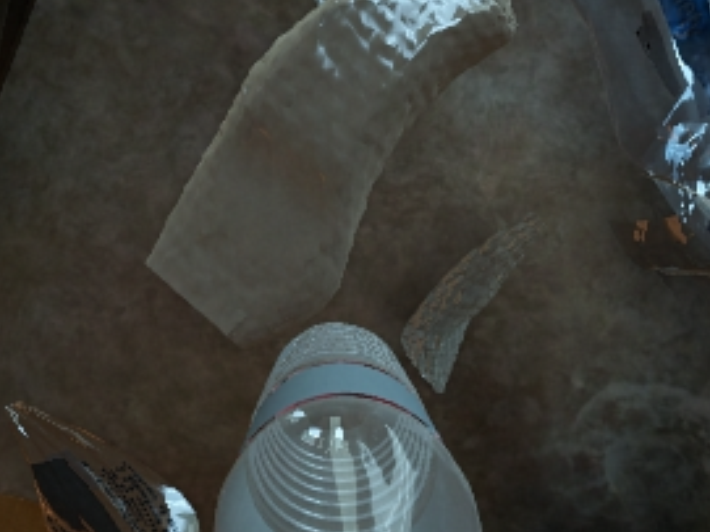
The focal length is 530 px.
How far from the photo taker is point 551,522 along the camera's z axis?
350 millimetres

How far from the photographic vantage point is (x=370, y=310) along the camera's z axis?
0.333 m

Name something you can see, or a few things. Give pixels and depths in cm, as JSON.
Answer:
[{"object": "translucent plastic packaging", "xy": [234, 213], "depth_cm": 29.9}]

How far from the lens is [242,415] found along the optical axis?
33.3cm

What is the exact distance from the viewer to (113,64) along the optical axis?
31.1 cm

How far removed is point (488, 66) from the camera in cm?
32.7

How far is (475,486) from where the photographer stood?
34.5 cm

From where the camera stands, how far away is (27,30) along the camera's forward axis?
306mm

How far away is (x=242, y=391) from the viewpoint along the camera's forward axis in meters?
0.332
